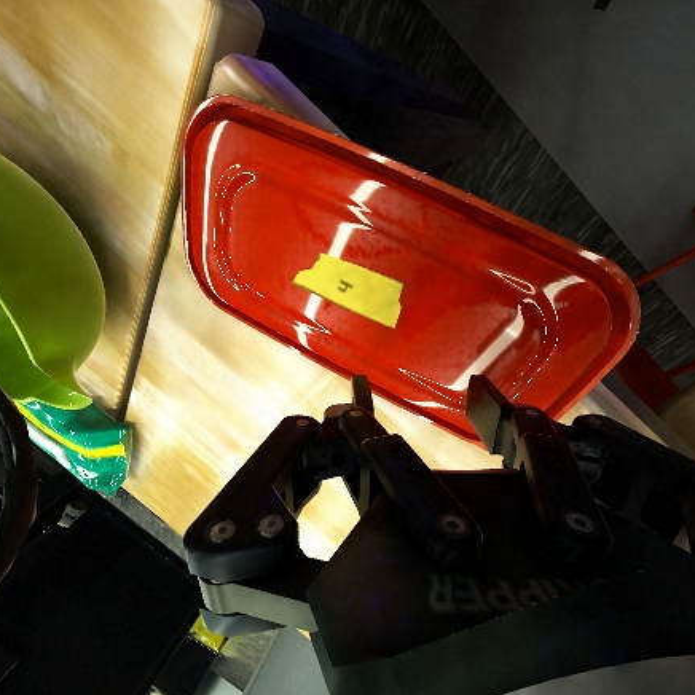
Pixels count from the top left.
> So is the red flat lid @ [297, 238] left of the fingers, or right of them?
left
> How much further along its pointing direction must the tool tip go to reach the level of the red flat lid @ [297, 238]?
4 cm
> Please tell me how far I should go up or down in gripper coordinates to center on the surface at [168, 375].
down by 5 cm
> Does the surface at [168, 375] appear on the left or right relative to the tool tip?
left
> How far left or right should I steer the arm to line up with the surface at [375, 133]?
left by 1 cm
